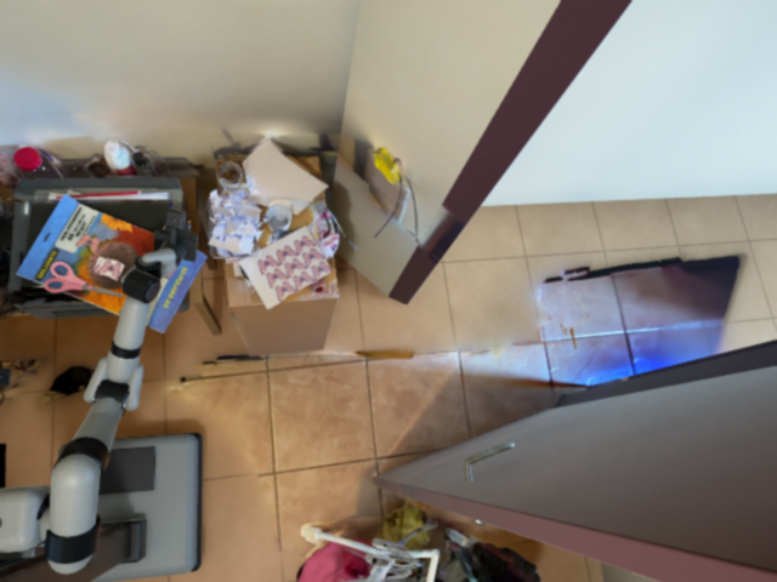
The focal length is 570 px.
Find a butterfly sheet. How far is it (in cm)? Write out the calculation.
Position in the image: (281, 277)
Edges: (253, 285), (318, 247)
Size in pixels = √((318 - 253)² + (285 - 247)²) = 75 px
Physical size ≈ 21.0 cm
Distance = focal length × physical size / size in pixels = 570 × 21.0 / 75 = 159.6 cm
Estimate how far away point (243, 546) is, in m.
2.200
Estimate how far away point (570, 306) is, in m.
2.705
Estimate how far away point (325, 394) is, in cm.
241.0
